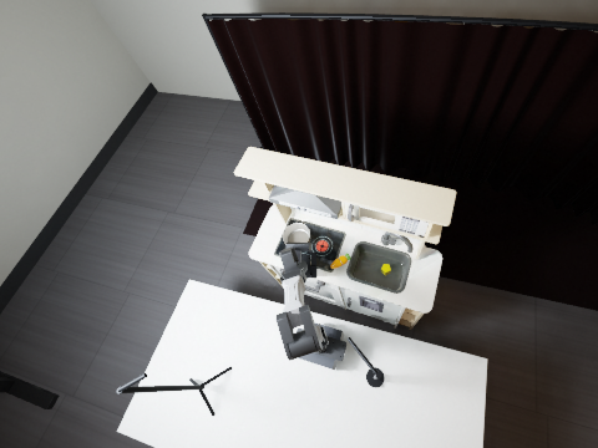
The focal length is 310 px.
Would the point at (272, 197) be farther from the viewpoint than the point at (581, 306)?
nope
What's the straight distance from the point at (272, 197) over to the point at (497, 420)? Roughly is fine. Reply in plain English.
About 1.5 m apart.
How much distance separates the camera from the point at (457, 133)? Roughly is fine. Reply in plain English.
1.6 m or so.
What depth would a depth sensor at the camera report for the point at (425, 319)? Roughly is fine. Reply in plain English.
Looks like 1.6 m.
Is the point at (197, 434) at less than 0.6 m from the camera?
nope
What's the camera's distance to the point at (497, 420)? Roughly is fine. Reply in plain English.
1.4 m from the camera.
